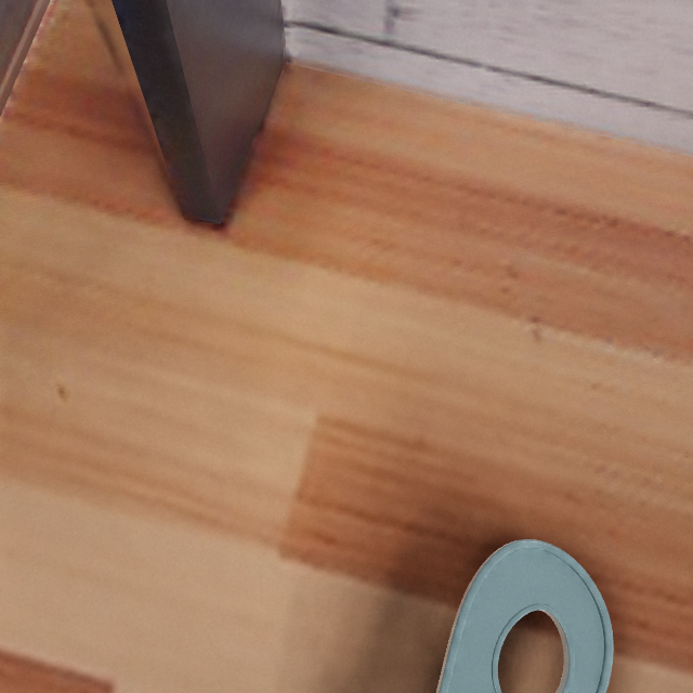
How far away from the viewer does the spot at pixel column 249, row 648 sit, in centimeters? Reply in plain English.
The depth of the spot at pixel column 249, row 648 is 16.1 centimetres.
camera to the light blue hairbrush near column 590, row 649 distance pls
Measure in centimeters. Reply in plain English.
The distance from the camera to the light blue hairbrush near column 590, row 649 is 14.8 centimetres.
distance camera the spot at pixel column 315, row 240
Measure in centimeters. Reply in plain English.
From where the picture was taken, the spot at pixel column 315, row 240 is about 18.4 centimetres away.
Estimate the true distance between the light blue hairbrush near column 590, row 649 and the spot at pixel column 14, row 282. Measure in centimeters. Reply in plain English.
The actual distance between the light blue hairbrush near column 590, row 649 and the spot at pixel column 14, row 282 is close to 13.9 centimetres.
